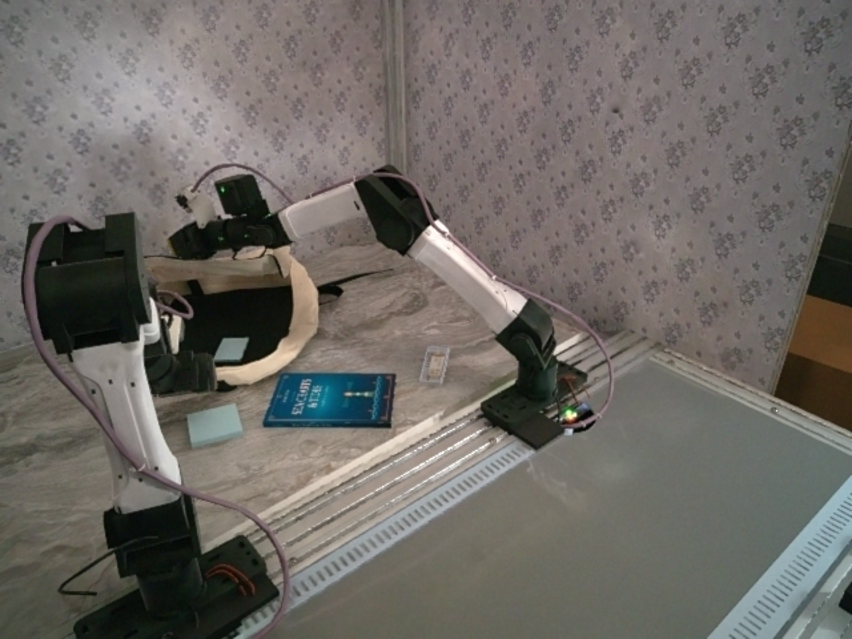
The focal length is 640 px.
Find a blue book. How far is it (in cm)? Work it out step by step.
Location: (334, 397)
Edges: (270, 400), (393, 400)
Size in the image = 393 - 270 = 123 px
True size ≈ 20.5 cm
Distance = focal length * true size / size in the image = 640 * 20.5 / 123 = 106.7 cm
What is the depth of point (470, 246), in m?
1.570
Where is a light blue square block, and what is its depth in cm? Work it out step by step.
Location: (212, 426)
Edges: (189, 431), (239, 419)
Size in the image = sqrt((239 - 189)^2 + (431 - 419)^2) = 51 px
True size ≈ 7.7 cm
Distance = focal length * true size / size in the image = 640 * 7.7 / 51 = 96.6 cm
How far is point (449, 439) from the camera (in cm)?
98.8
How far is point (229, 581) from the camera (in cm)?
73.8
